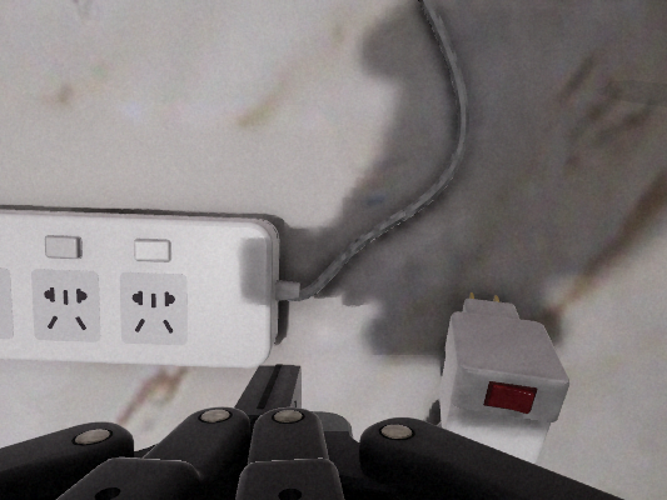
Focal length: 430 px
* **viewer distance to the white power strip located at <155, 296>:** 20.4 cm
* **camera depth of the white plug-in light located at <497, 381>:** 16.4 cm
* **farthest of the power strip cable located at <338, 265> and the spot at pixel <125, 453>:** The power strip cable located at <338, 265>
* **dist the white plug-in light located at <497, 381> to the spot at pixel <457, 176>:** 11.0 cm
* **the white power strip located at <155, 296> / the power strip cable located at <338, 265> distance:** 9.1 cm
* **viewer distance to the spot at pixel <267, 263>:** 20.3 cm
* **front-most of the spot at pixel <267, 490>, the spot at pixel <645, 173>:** The spot at pixel <267, 490>
